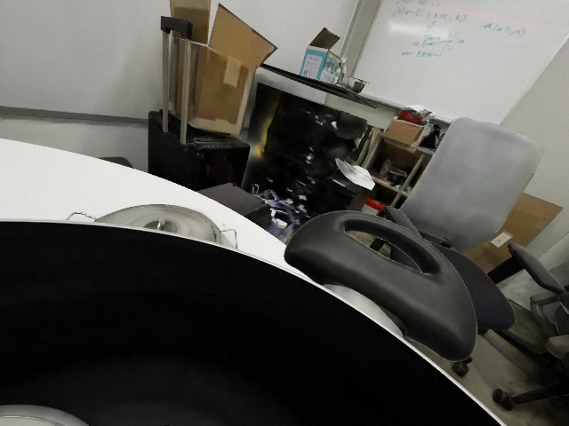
Find the distance between the desk chair at column 449, row 192 and the camera. Roughly is fine. Reply in plain English. Answer: Estimated at 41 inches.
In terms of distance to the camera, which is greater: pixel column 297, row 53 or pixel column 54, row 142? Reply in plain English. Answer: Pixel column 297, row 53 is the more distant one.
Can you see whether pixel column 289, row 169 or pixel column 259, row 347 is farther from the camera? Reply in plain English. Answer: Pixel column 289, row 169 is deeper.
Which is closer: pixel column 242, row 68, pixel column 534, row 166? Reply in plain English. Answer: Going with pixel column 242, row 68.
Give me the depth of pixel column 163, row 208. Roughly is fine. Reply in plain English. Answer: 7 inches from the camera.
how far is it the desk chair at column 449, row 192 to pixel column 534, row 166
Roughly is fine. Reply in plain English. Answer: About 13 inches.
Measure how far pixel column 54, row 142 and pixel column 289, row 169 are from each other. Roughly is fine. Reply in plain English. Answer: That's roughly 41 inches.
